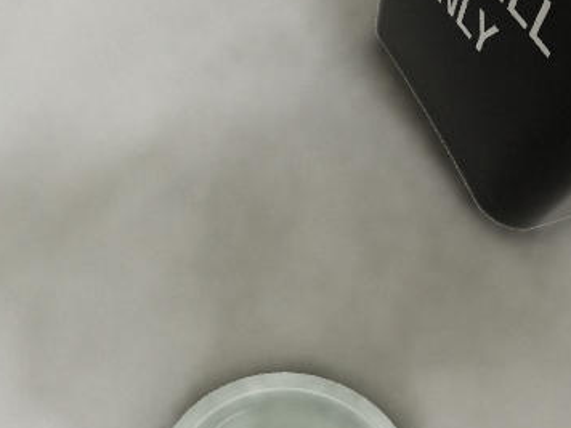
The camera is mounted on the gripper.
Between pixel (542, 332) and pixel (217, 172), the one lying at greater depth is pixel (217, 172).
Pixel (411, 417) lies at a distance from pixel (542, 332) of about 7.7 centimetres.
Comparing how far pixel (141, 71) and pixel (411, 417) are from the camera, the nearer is pixel (411, 417).
